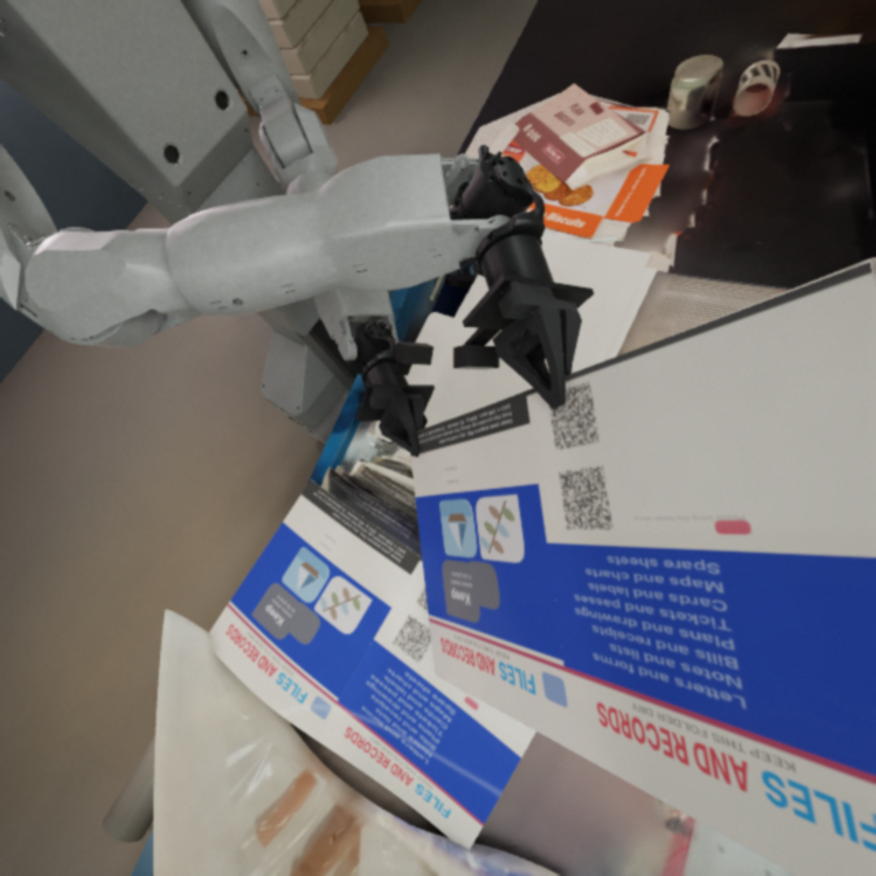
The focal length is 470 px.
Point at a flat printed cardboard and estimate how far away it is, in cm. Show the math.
Position in the image: (301, 612)
Opposite edges: (253, 565), (519, 759)
Size in pixels = sqrt((519 - 253)^2 + (759 - 565)^2) = 329 px
Actual size: about 48.7 cm
Distance from the camera = focal length * actual size / size in pixels = 470 * 48.7 / 329 = 69.6 cm
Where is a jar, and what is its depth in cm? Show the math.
Position in the image: (689, 103)
Opposite edges: (670, 85), (715, 97)
Size in pixels = sqrt((715 - 670)^2 + (97 - 85)^2) = 47 px
Actual size: about 11.7 cm
Distance from the camera = focal length * actual size / size in pixels = 470 * 11.7 / 47 = 117.0 cm
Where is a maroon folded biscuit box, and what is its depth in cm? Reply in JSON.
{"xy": [567, 130], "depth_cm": 119.2}
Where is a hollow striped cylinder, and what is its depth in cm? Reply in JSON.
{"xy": [764, 77], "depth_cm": 117.0}
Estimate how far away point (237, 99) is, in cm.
74.9
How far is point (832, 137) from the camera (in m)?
1.154
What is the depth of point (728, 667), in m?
0.281
